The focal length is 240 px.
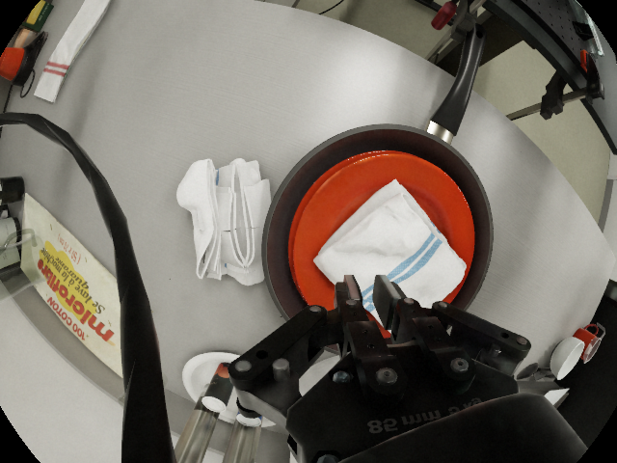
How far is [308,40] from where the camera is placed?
27.7 centimetres

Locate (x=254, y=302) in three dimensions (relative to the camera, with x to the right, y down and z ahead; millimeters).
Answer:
(-82, 108, 356)

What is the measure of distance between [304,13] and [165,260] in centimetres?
44.8

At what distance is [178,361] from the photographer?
39.0 centimetres

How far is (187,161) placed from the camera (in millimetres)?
315

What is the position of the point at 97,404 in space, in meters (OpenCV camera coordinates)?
(-0.441, 0.362, 0.279)

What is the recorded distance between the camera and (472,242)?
293 mm

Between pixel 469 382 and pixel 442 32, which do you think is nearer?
pixel 469 382

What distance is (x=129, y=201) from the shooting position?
0.33m

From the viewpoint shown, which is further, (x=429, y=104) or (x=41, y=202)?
(x=41, y=202)

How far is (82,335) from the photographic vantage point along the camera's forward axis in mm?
377

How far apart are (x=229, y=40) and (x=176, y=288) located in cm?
40.3

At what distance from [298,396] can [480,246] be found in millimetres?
337

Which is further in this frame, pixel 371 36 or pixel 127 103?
pixel 127 103

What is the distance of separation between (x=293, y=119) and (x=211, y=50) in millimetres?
180

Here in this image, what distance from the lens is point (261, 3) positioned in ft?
0.86

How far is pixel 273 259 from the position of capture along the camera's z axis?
0.983ft
